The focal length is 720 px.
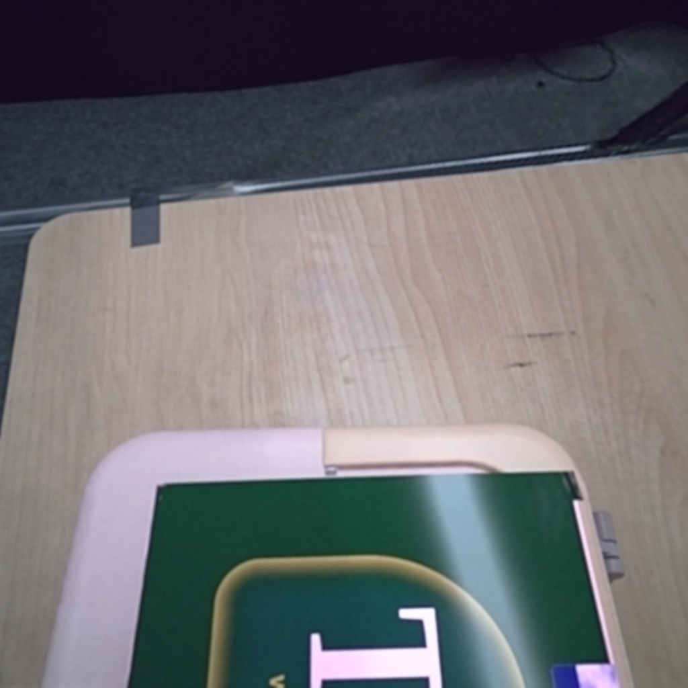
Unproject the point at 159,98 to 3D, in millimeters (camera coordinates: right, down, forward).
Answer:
(-407, -541, 1586)

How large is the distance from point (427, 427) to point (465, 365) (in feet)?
0.68

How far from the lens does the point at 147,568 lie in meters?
0.12

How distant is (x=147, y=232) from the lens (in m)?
0.48

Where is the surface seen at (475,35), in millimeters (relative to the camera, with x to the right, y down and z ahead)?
(299, -703, 1637)

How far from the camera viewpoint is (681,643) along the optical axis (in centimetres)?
32.7

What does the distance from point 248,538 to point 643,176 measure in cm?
48.7

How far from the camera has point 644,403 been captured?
1.326 ft

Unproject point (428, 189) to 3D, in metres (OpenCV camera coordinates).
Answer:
(0.060, -0.110, 0.512)

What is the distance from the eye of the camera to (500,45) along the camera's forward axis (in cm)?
166.0

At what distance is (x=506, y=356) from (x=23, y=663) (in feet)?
0.96

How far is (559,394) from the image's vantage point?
0.41 meters

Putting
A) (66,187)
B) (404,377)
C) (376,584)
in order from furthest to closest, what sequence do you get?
(66,187), (404,377), (376,584)

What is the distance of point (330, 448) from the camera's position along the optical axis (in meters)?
0.21

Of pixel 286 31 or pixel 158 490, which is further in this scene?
pixel 286 31

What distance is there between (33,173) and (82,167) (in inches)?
3.71

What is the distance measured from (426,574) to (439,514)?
11 millimetres

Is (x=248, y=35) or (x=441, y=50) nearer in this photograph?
(x=248, y=35)

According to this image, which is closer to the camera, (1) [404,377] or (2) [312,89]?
(1) [404,377]

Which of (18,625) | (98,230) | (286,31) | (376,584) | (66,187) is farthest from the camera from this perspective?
(286,31)

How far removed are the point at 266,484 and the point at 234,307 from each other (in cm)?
32.8

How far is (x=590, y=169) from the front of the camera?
20.65 inches

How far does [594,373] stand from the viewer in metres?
0.42
